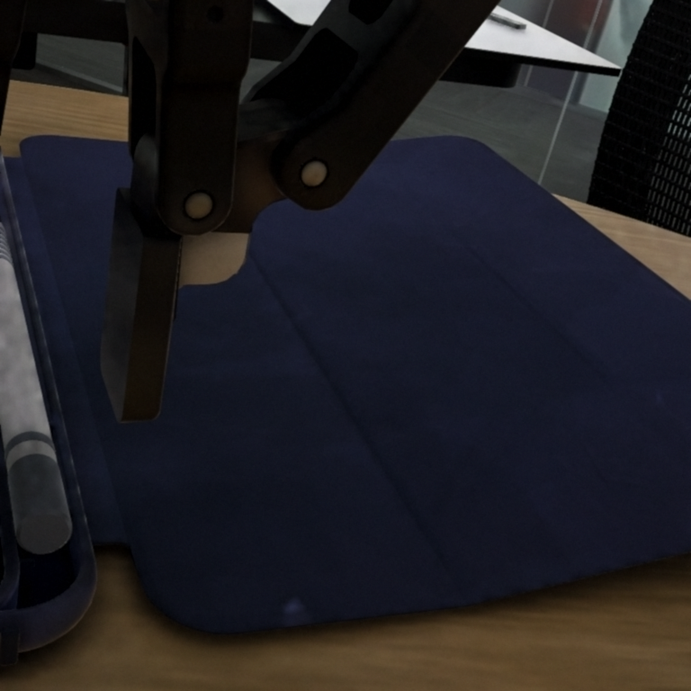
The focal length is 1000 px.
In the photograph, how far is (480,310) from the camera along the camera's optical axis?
301 millimetres

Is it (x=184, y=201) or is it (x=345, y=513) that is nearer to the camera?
(x=184, y=201)

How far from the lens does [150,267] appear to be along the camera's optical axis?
0.161 meters

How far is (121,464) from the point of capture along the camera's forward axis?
214 mm

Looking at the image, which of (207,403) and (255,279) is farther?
(255,279)

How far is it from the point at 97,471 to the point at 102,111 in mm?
252

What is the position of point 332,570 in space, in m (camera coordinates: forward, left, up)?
(0.200, 0.003, -0.045)

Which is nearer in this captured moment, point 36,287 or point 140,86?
point 140,86

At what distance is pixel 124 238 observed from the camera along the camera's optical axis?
0.558ft

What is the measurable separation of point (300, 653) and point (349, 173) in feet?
0.287

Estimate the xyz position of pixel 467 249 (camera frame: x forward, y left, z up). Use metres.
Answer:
(0.337, -0.041, 0.032)

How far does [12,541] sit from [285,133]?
0.086 m

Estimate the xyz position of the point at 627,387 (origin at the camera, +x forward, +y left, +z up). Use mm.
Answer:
(271, -77, -11)

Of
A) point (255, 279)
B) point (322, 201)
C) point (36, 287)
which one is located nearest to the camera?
point (322, 201)

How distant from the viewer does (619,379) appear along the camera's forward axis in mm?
274

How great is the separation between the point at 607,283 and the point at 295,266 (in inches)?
3.99

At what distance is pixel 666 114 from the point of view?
0.545 meters

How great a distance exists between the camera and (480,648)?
194 millimetres

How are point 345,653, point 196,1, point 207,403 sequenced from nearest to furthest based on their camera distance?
point 196,1, point 345,653, point 207,403

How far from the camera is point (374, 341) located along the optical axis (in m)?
0.282

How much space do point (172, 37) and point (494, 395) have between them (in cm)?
15.2

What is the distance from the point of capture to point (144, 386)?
0.172 m

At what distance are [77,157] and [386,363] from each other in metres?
0.158
